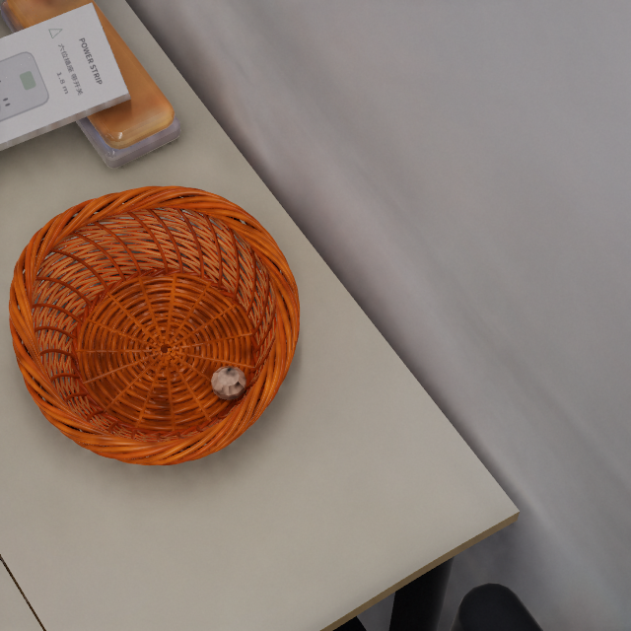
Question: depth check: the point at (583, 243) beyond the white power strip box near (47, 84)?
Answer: No.

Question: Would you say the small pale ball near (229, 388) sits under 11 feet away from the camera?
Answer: Yes.

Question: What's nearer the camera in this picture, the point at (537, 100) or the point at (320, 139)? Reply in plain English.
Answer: Looking at the point at (537, 100) and the point at (320, 139), the camera sits closer to the point at (537, 100).

